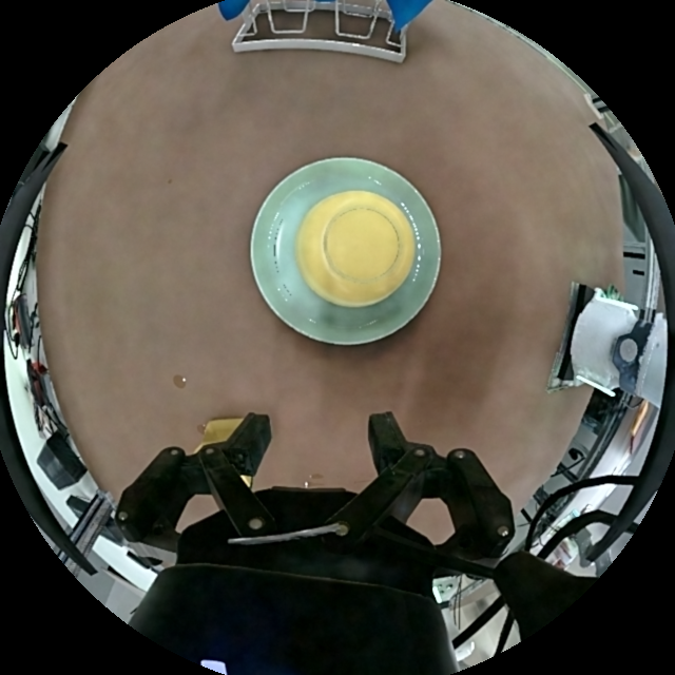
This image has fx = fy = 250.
How far away does pixel (x=264, y=464) sit from the point where this was shot? (in cm) 30.3 centimeters.
In terms of distance to the camera, which is greater: the small yellow dish at (x=366, y=239) or pixel (x=524, y=297)? Pixel (x=524, y=297).
For this image, determine the depth of the plate at (x=346, y=177). (in cm) 21.1 centimeters.
Give me the depth of pixel (x=417, y=219). (in cm) 22.6 centimeters.
Range to pixel (x=253, y=347)? (in cm) 25.6 centimeters.
need distance the small yellow dish at (x=366, y=239) to the plate at (x=346, y=177)
(in cm) 8.5 centimeters.
Could you check if pixel (x=583, y=314) is closer to the camera than 50 centimeters? (Y/N) Y.
Quick one: depth of pixel (x=134, y=259)? (in cm) 21.3 centimeters.
